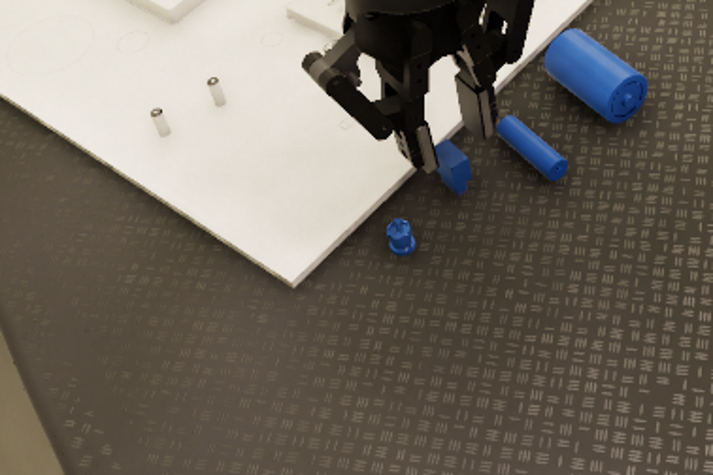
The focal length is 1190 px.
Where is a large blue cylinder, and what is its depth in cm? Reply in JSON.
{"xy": [580, 78], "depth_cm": 70.3}
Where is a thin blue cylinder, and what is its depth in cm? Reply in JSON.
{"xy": [521, 138], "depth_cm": 69.2}
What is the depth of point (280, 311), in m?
0.648
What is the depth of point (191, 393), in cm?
62.0
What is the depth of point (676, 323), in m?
0.606
